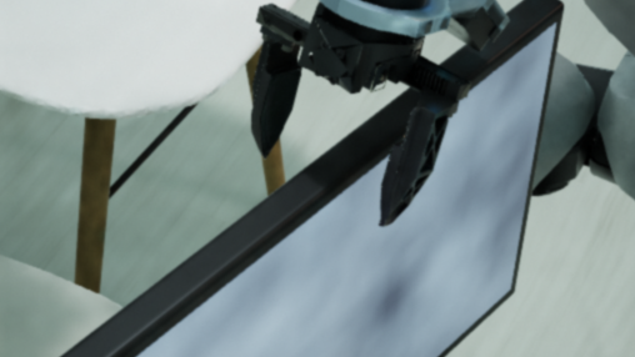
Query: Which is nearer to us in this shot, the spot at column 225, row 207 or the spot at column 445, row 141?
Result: It's the spot at column 445, row 141.
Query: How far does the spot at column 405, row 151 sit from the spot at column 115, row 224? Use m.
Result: Around 1.100 m.
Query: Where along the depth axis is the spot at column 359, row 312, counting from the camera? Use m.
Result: It's 1.080 m away.
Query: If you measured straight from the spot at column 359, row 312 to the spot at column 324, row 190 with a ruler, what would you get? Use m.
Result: Looks like 0.128 m.
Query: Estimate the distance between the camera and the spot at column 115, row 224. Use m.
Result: About 2.017 m from the camera.
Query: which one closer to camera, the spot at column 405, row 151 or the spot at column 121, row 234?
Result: Looks like the spot at column 405, row 151.
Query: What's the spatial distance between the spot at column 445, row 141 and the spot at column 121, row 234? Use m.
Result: Roughly 0.990 m.
